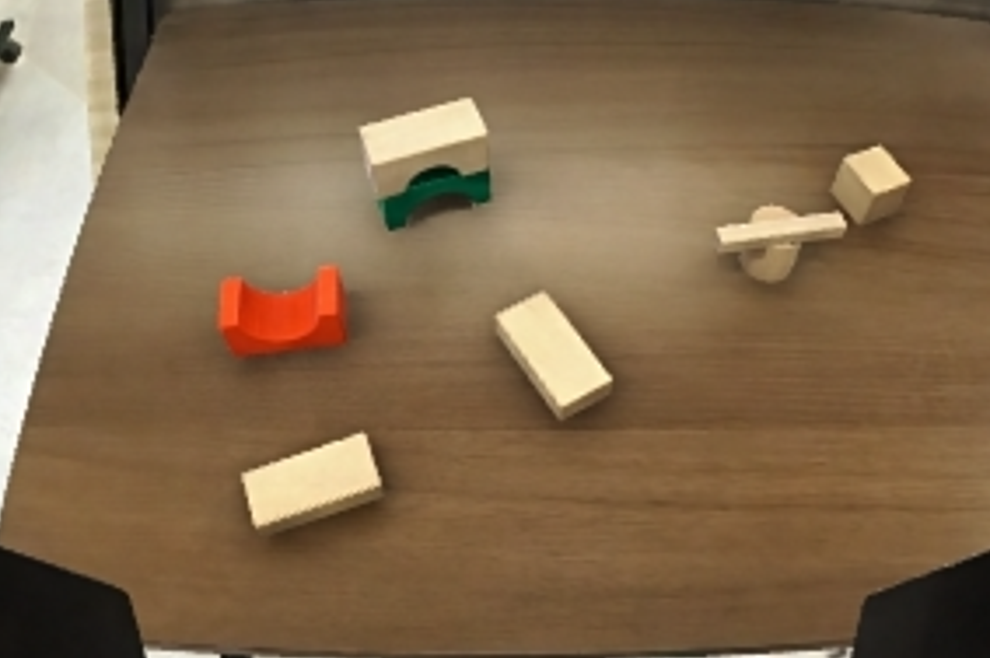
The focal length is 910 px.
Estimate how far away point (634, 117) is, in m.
0.534
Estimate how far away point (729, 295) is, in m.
0.467
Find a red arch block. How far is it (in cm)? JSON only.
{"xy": [253, 316], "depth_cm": 43.9}
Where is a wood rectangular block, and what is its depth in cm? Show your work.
Location: (337, 488)
Edges: (249, 506), (373, 464)
Apparent size = √((373 − 249)² + (506 − 464)²) = 131 px
Real size ≈ 6.0 cm
Distance = focal length × real size / apparent size = 910 × 6.0 / 131 = 41.7 cm
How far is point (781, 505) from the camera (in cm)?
40.8
